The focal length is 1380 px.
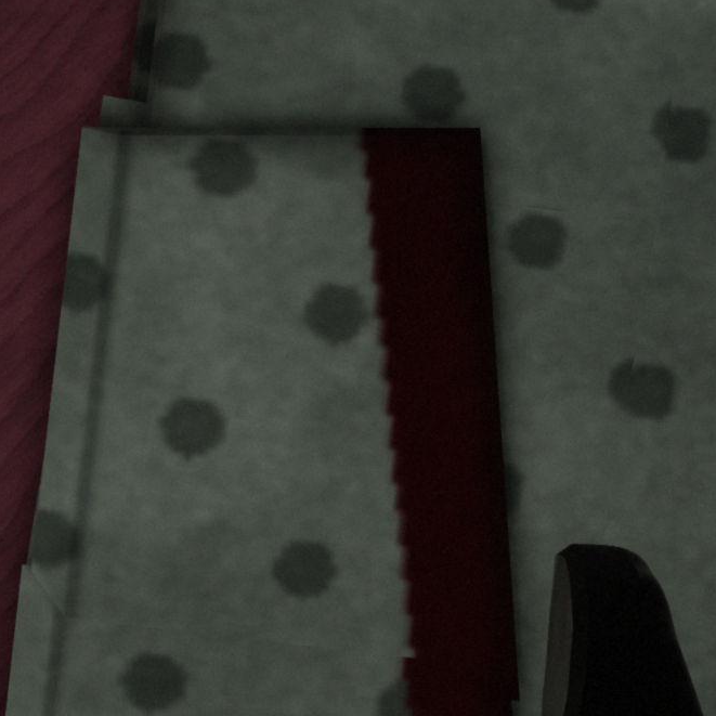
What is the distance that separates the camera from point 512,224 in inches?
7.70

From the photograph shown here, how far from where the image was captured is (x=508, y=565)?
0.649ft

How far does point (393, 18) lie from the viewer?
192 mm

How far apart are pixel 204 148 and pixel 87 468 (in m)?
0.047

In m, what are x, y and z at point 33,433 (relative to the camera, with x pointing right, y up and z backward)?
(-0.048, -0.011, -0.206)

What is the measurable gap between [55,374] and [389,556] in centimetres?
5.3

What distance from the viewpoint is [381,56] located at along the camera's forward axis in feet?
0.632

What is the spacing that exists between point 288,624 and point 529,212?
67mm

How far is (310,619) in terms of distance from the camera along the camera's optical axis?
0.197 meters

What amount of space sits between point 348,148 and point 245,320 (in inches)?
1.09

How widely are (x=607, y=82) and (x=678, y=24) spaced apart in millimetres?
13

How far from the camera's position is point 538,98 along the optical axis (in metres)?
0.194

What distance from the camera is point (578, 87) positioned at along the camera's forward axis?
0.636 ft

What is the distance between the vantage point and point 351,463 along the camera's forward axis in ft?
0.638

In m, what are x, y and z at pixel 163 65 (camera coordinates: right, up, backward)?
(-0.027, 0.041, -0.192)

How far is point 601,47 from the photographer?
0.193 metres

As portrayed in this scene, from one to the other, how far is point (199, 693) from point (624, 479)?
0.220ft

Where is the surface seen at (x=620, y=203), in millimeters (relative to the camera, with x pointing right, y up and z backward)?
(37, 22, -196)
